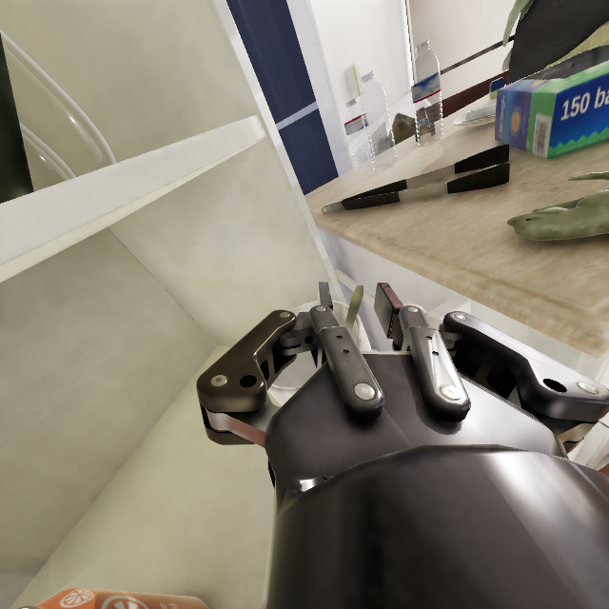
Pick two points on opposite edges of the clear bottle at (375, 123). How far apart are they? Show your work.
True size ≈ 6.2 cm
Edges: (363, 126), (390, 121)
Apparent size = √((390 − 363)² + (126 − 121)²) = 27 px
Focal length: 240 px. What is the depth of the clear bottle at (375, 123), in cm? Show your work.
Depth = focal length × true size / apparent size = 240 × 6.2 / 27 = 55.1 cm
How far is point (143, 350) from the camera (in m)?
0.34
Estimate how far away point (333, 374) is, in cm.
8.2
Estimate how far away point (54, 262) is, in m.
0.27
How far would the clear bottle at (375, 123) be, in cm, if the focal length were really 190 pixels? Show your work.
Depth = focal length × true size / apparent size = 190 × 6.2 / 27 = 43.6 cm
